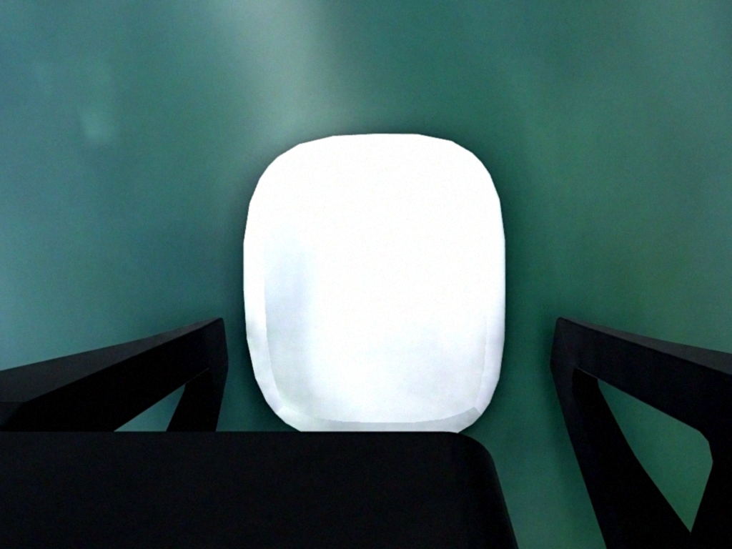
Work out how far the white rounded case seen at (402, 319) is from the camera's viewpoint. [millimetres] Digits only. 138
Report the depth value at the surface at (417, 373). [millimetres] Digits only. 140
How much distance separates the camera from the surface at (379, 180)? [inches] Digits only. 5.4
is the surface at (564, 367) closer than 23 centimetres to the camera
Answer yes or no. Yes
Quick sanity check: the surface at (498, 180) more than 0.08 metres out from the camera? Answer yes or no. Yes
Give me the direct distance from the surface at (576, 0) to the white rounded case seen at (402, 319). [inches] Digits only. 3.9
